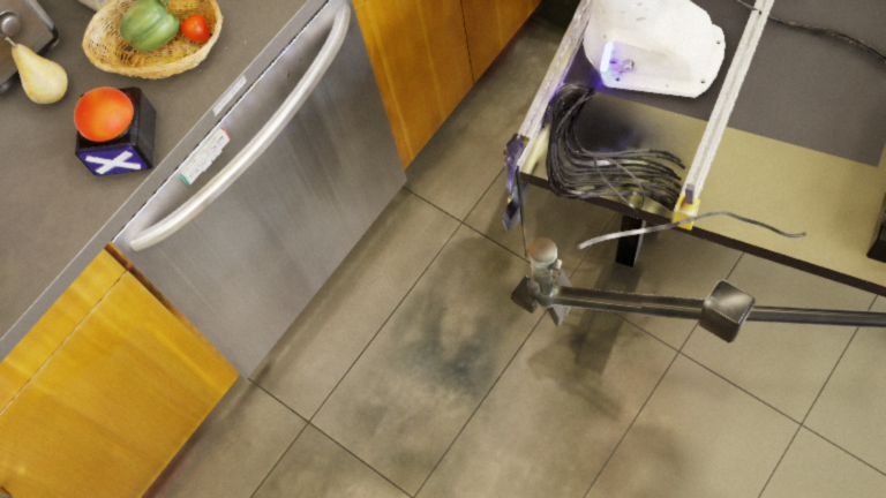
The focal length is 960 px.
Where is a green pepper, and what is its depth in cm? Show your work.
Position in the image: (155, 19)
Opposite edges: (119, 25), (178, 25)
Apparent size = 178 - 119 = 59 px
Real size: about 9.0 cm
Depth = focal length * real size / apparent size = 960 * 9.0 / 59 = 146.4 cm
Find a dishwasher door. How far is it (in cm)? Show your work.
Position in the image: (303, 114)
Opposite edges: (176, 312), (378, 87)
Apparent size = sqrt((378 - 176)^2 + (312 - 87)^2) = 302 px
Real size: about 59.2 cm
Depth = focal length * real size / apparent size = 960 * 59.2 / 302 = 188.2 cm
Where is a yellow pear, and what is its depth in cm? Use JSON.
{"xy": [36, 72], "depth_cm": 150.6}
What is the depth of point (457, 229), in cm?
234.0
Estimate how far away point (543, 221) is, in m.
2.321
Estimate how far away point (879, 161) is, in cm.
143.0
